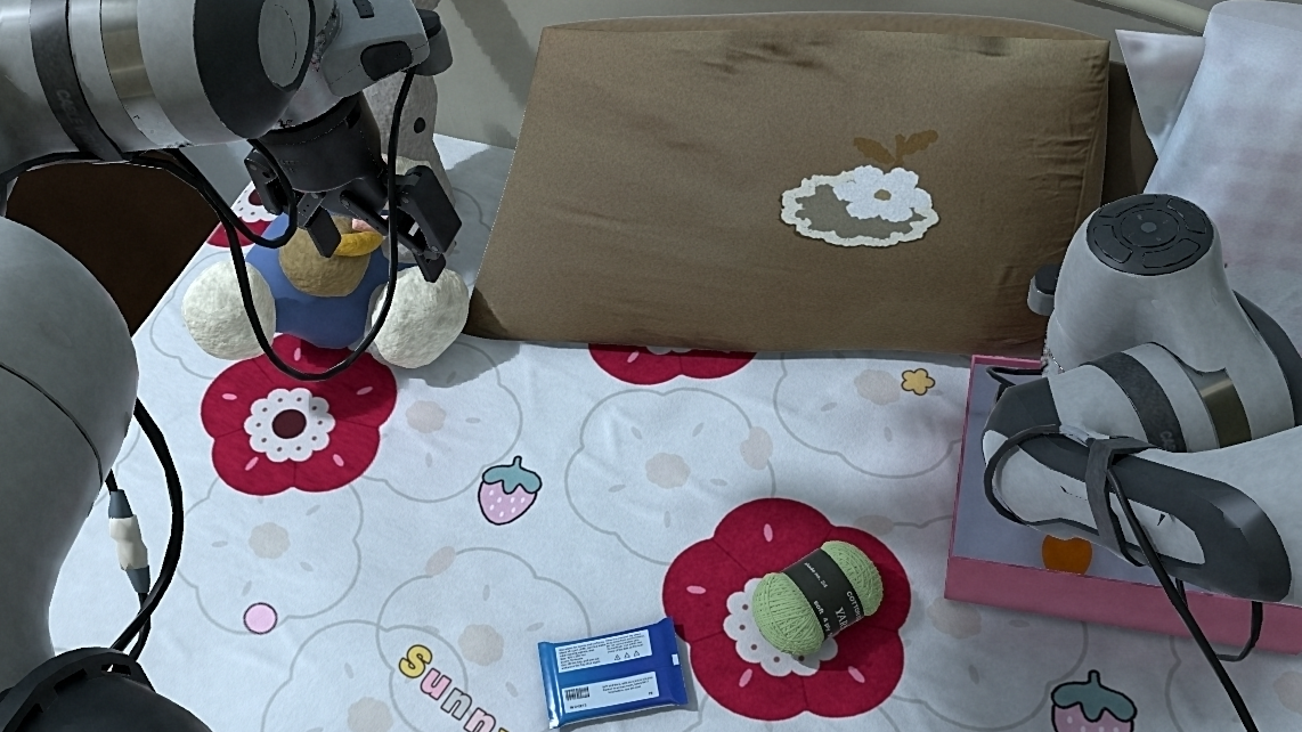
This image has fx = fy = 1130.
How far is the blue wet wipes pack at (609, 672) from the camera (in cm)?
105.6
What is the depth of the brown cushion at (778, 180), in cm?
104.8
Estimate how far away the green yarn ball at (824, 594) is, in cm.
101.0
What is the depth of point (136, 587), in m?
0.58
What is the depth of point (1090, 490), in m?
0.61
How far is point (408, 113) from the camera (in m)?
1.17
